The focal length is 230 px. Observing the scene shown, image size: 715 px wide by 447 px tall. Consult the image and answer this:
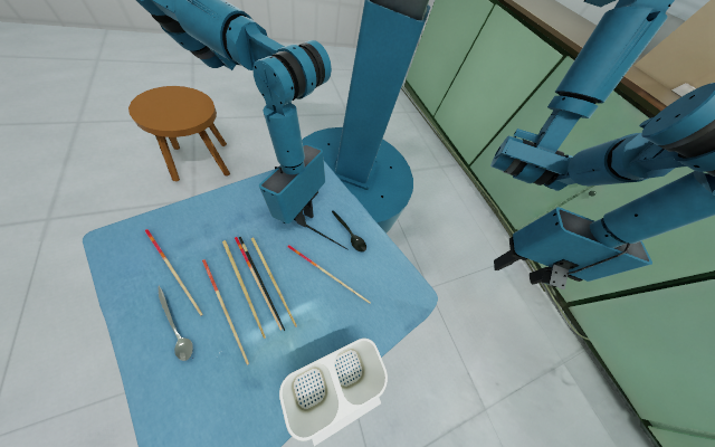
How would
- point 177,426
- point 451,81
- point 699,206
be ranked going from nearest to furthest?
point 699,206 → point 177,426 → point 451,81

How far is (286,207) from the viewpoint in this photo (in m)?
0.41

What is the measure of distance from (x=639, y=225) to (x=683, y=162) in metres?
0.08

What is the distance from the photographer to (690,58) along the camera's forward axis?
2.691ft

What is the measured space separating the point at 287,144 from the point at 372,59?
397 mm

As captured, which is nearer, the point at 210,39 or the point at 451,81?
the point at 210,39

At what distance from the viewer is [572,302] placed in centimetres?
113.5

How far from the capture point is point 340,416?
0.31m

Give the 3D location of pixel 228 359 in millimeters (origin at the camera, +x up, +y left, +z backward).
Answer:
(-246, 234, -409)

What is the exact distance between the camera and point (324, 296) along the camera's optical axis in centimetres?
49.8

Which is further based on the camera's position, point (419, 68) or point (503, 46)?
point (419, 68)

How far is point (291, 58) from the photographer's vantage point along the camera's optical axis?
0.29 meters

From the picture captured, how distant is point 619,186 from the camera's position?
0.90 metres

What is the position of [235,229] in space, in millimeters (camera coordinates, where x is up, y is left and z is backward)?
(-14, 288, -533)

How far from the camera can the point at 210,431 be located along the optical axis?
35.9 cm

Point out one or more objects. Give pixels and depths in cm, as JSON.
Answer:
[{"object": "silver spoon", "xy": [187, 348], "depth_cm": 40.3}, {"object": "stool", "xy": [191, 110], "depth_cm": 95.2}]

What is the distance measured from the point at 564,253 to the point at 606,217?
69 millimetres

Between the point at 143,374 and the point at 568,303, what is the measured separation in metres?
1.64
